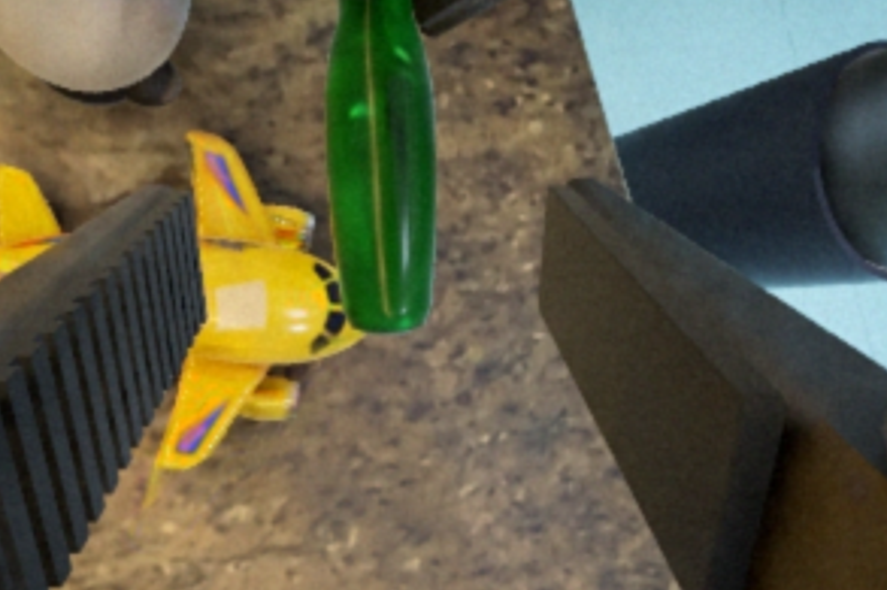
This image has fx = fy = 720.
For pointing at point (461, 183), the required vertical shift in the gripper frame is down.
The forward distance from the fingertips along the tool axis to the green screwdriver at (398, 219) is 2.9 cm.
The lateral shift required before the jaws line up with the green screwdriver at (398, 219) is 0.5 cm to the right.
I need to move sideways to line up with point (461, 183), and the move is 3.7 cm to the right.
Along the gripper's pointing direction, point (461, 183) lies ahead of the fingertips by 20.0 cm.
